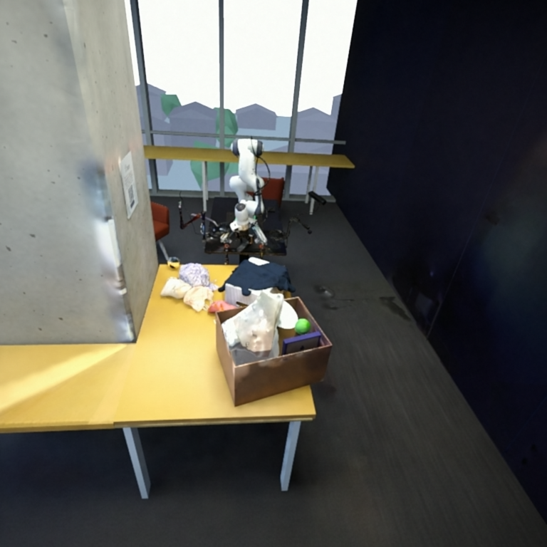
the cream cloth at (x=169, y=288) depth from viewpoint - 230 cm
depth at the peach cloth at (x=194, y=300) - 229 cm
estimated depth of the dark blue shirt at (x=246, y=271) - 235 cm
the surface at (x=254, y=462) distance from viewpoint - 224 cm
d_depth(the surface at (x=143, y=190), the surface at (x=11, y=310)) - 34 cm
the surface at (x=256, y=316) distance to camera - 173 cm
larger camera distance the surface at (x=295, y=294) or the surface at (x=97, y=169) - the surface at (x=295, y=294)
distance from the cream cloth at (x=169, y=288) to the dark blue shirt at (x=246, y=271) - 49 cm
